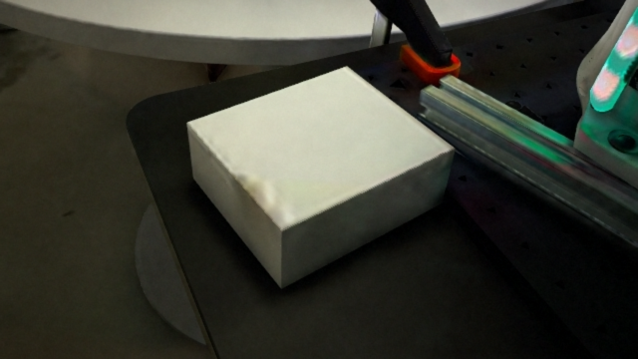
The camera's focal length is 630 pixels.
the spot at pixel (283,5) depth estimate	54.2 cm
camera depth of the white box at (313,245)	28.2 cm
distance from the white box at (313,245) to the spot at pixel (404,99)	13.8 cm
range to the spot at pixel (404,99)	38.2 cm
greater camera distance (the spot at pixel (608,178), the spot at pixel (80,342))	The spot at pixel (80,342)
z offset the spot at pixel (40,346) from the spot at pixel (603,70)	83.1 cm
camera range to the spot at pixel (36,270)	124.8 cm
